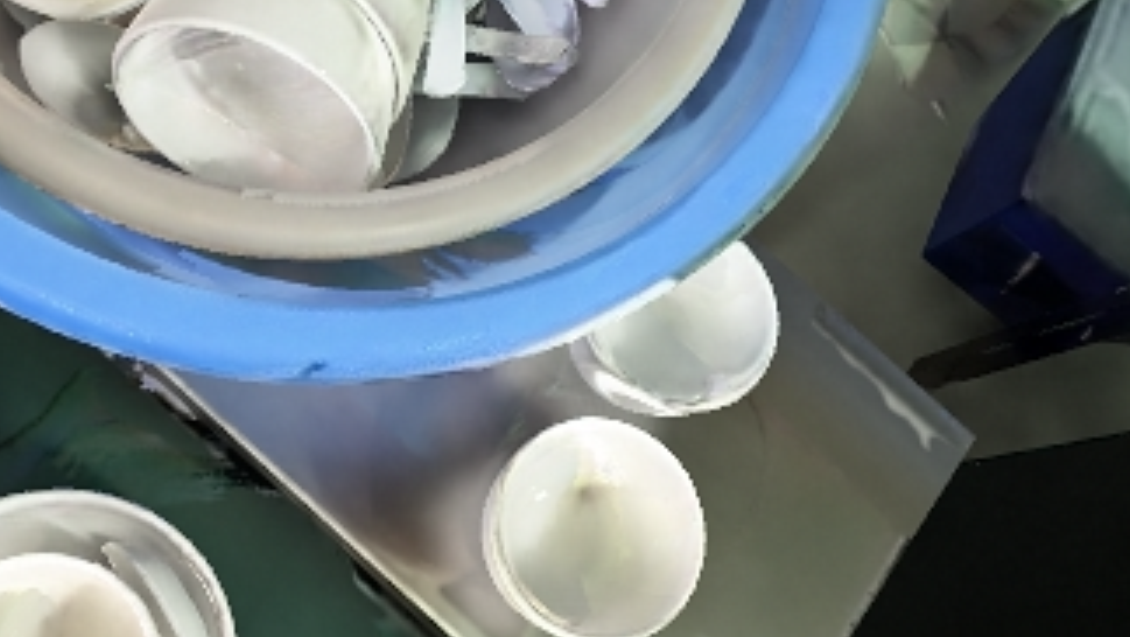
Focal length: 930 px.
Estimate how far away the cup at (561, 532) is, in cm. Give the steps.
Physical size ≈ 7.3 cm
Endpoints: (482, 532), (703, 532)
Size in pixels = 703 - 482 = 221 px
Depth = focal length × physical size / size in pixels = 930 × 7.3 / 221 = 30.7 cm
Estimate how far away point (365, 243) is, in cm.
24.9
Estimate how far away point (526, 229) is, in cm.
34.9
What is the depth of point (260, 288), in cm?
32.2
